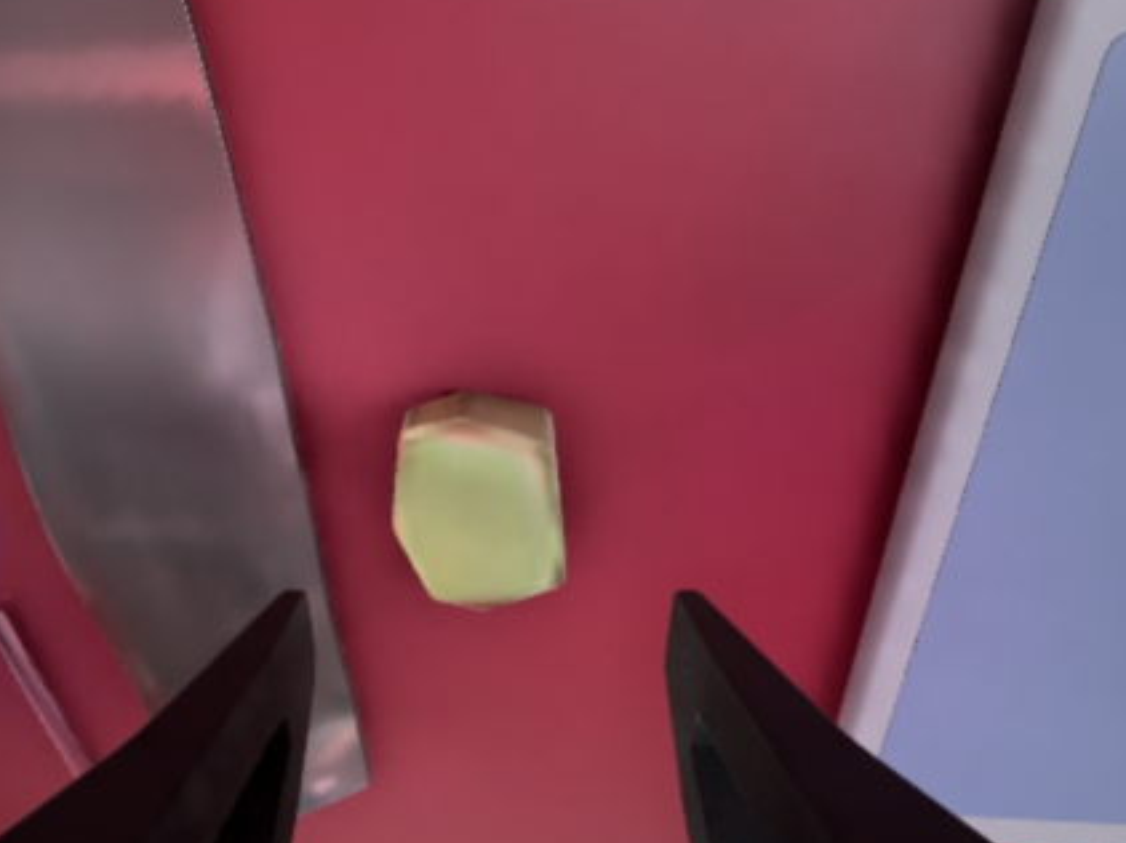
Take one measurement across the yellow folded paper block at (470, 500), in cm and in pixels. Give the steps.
True size ≈ 2.7 cm
Opposite edges: (392, 507), (559, 494)
Apparent size = sqrt((559 - 392)^2 + (507 - 494)^2) = 168 px
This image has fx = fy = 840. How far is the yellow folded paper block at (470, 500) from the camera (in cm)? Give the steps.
Depth = focal length * true size / apparent size = 840 * 2.7 / 168 = 13.5 cm
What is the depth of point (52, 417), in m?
0.129
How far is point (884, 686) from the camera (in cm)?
14.8
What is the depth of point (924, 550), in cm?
13.4
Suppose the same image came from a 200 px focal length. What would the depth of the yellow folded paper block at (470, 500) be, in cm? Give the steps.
Depth = focal length * true size / apparent size = 200 * 2.7 / 168 = 3.2 cm
